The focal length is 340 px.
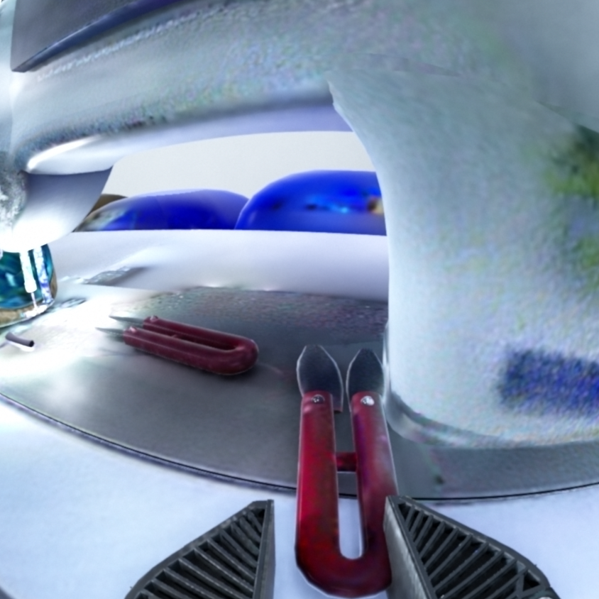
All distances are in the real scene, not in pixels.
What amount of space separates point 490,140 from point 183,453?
0.155m

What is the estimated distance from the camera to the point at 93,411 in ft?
0.471

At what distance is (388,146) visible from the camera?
0.294 feet

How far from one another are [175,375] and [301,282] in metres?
0.175

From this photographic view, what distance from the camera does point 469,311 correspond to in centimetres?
10.2

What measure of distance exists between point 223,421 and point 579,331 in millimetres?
151

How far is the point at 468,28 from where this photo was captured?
0.221ft

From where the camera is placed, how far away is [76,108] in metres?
0.108

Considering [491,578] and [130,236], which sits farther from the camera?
[130,236]

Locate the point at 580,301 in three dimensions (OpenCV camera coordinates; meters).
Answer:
(0.097, 0.001, 0.092)

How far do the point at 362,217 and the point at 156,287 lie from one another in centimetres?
41.3

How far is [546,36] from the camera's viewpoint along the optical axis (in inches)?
2.40

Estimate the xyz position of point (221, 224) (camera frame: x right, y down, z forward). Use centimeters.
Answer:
(-17.9, -17.0, 76.0)

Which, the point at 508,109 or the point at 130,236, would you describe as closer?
the point at 508,109

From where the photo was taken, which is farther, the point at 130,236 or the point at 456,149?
the point at 130,236

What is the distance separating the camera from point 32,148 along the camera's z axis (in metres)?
0.126

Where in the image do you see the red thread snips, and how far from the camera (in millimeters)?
[316,466], 99 millimeters

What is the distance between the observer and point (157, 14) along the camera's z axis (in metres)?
0.084
